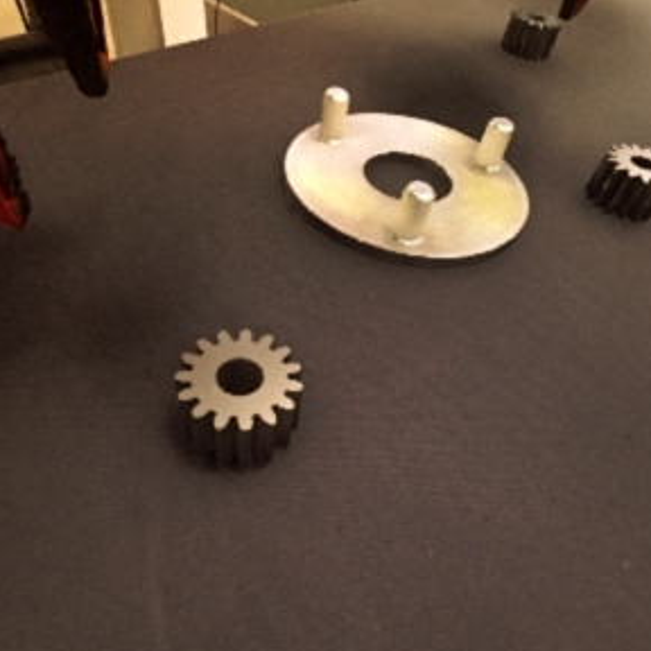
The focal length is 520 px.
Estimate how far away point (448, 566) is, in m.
0.168
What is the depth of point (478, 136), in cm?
34.6
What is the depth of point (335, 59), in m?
0.391
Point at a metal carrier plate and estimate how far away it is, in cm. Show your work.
Position in the image: (457, 233)
Opposite edges: (285, 161), (528, 205)
Span in pixels = √((528 - 285)² + (205 - 161)²) = 247 px
Actual span ≈ 13.6 cm
Depth = focal length · actual span / span in pixels = 520 · 13.6 / 247 = 28.6 cm
